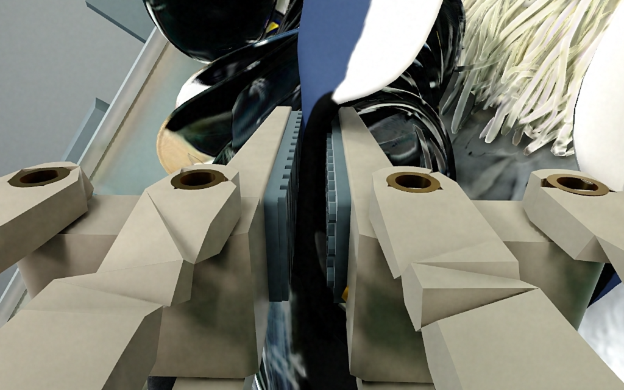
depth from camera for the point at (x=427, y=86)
26.7 centimeters.
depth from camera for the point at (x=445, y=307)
2.7 centimeters.
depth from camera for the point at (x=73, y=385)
2.0 centimeters.
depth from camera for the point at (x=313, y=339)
24.0 centimeters.
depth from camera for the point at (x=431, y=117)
24.7 centimeters.
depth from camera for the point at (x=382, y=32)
6.8 centimeters.
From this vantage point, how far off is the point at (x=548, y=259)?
4.1 centimeters.
